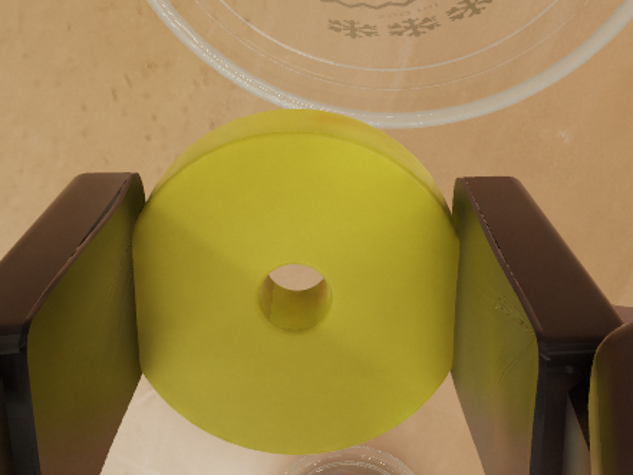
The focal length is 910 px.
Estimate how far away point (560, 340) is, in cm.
6.1
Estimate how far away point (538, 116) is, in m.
0.260
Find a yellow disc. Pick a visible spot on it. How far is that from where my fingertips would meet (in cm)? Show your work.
Where the fingertips would meet: at (296, 258), depth ≈ 10.1 cm
Yellow disc: at (379, 335), depth ≈ 9.5 cm
Ahead = object depth - fingertip depth = 9.5 - 10.1 = -0.6 cm
Right of the fingertips ≈ 0.9 cm
Down from the fingertips ≈ 0.7 cm
Straight-line distance = √(ahead² + right² + down²) = √((-0.6)² + 0.9² + 0.7²) = 1.3 cm
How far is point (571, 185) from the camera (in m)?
0.266
